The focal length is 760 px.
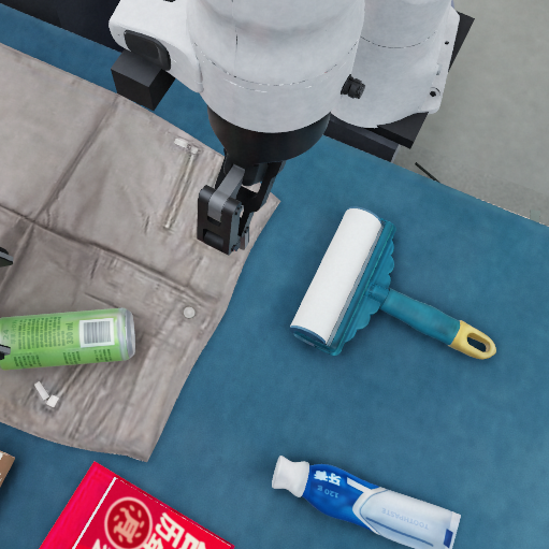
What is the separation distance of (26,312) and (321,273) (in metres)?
0.34

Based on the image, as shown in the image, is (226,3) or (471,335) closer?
(226,3)

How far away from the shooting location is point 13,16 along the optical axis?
38.12 inches

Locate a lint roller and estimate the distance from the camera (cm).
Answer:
[361, 301], 84.8 cm

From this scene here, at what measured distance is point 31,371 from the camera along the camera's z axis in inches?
32.27

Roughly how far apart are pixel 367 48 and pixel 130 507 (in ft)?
1.79

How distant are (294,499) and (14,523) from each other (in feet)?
0.96

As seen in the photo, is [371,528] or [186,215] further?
[186,215]

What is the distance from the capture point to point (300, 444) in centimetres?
81.8

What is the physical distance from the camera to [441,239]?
0.91 m

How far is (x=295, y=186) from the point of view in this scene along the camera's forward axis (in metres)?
0.92

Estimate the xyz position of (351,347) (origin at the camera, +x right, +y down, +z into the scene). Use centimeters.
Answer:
(8.6, 8.2, 85.6)

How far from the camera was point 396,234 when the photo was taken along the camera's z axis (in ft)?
2.96

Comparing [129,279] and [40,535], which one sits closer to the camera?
[40,535]

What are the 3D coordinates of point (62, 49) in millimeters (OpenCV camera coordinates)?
(-274, -291, 956)

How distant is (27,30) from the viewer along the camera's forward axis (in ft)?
3.16

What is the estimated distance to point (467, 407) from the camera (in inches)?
33.20

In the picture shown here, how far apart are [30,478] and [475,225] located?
58.0 cm

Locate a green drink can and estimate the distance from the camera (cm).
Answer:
(87, 332), 78.0 cm
